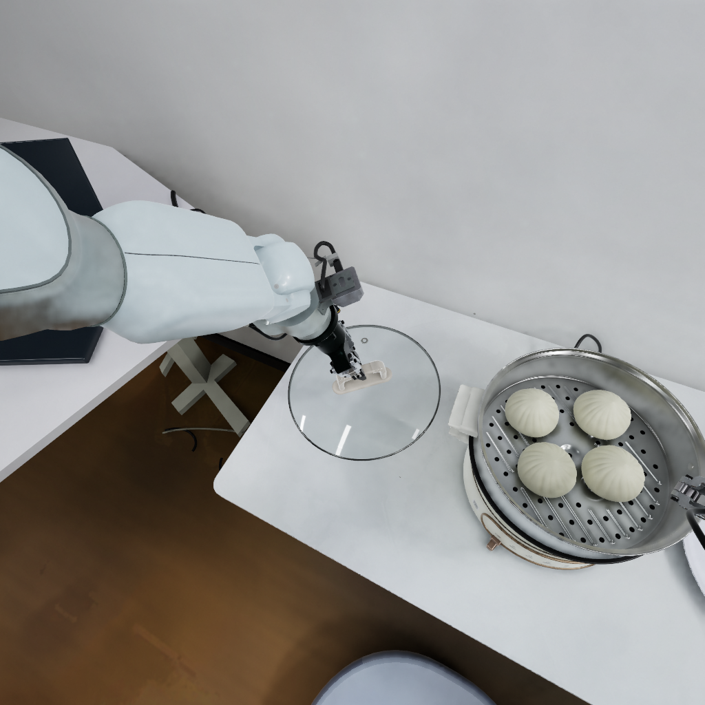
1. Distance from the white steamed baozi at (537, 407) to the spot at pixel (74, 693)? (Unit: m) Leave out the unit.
1.6
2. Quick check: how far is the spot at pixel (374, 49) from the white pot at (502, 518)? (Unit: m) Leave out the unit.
0.7
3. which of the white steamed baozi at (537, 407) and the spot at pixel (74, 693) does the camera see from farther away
spot at pixel (74, 693)
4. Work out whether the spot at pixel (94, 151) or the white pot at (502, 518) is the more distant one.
spot at pixel (94, 151)
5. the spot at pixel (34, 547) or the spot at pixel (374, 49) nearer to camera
spot at pixel (374, 49)
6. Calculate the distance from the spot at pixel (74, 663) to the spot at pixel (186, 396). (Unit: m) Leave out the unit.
0.9
